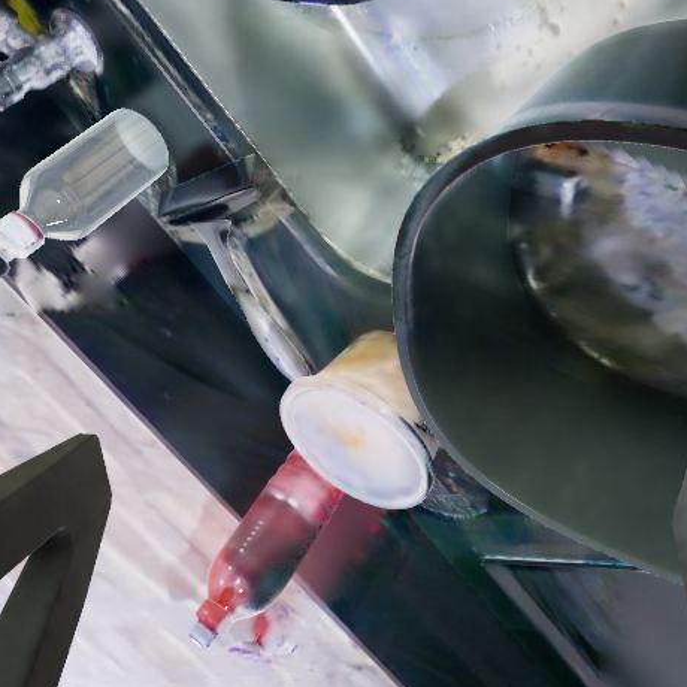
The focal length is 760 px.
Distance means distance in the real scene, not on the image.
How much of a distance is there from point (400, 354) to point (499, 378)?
8.0 centimetres

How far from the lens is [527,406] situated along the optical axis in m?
0.41

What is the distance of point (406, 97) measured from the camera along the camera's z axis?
581 millimetres

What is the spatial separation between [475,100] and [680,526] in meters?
0.49

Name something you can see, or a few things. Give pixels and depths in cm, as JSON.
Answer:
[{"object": "chrome tap", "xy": [24, 69], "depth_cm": 47.3}, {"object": "red bottle", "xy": [262, 560], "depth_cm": 54.4}, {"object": "clear bottle", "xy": [124, 154], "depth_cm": 50.5}]

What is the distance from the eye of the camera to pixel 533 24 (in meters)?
0.49

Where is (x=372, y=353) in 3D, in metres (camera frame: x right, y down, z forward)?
(0.020, 0.007, 0.523)

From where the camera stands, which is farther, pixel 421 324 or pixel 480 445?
pixel 480 445

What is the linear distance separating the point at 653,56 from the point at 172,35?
1.089ft

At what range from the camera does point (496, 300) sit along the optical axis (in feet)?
1.32

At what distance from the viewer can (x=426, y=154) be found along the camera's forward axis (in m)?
0.59

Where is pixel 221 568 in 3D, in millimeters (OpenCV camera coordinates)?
(-86, 160, 544)

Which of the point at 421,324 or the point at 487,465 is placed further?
the point at 487,465

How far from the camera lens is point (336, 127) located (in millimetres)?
560

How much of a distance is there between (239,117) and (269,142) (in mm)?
26

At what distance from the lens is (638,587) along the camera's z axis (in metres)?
0.58

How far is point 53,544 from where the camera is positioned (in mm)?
110
